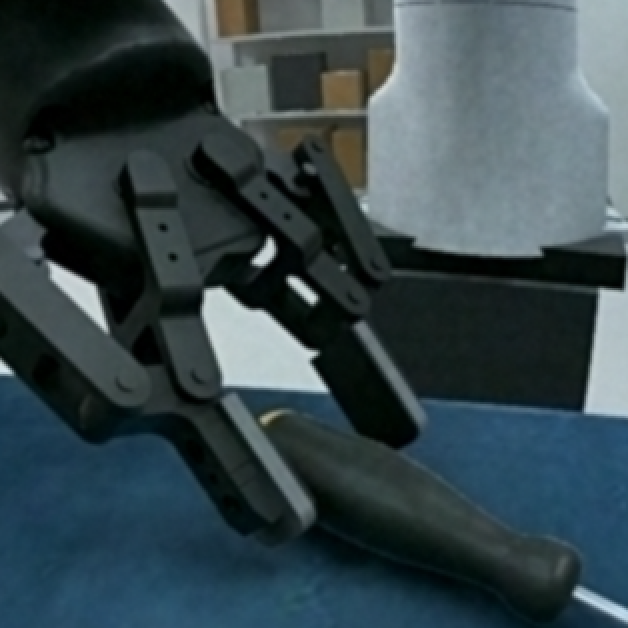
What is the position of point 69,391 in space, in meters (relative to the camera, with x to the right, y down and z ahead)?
(-0.060, 0.018, 0.166)

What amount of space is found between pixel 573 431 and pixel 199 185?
15.1 cm

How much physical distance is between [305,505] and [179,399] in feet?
0.129

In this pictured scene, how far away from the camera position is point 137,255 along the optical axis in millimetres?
177

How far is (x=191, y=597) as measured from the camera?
17.2 cm

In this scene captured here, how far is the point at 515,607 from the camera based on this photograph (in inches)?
5.95

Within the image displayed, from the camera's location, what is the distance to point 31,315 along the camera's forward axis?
0.490 feet

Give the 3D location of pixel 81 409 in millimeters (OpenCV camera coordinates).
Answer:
(-56, 22, 165)

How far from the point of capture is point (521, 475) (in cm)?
21.6

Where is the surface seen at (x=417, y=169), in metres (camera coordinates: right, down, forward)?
(0.059, -0.085, 0.406)

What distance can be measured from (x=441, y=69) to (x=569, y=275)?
5.26 inches

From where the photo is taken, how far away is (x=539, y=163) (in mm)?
380

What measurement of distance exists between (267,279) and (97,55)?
0.269 feet

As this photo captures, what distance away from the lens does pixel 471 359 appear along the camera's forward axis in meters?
0.414

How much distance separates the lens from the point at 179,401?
16.5cm

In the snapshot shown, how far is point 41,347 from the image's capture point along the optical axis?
15.2 cm
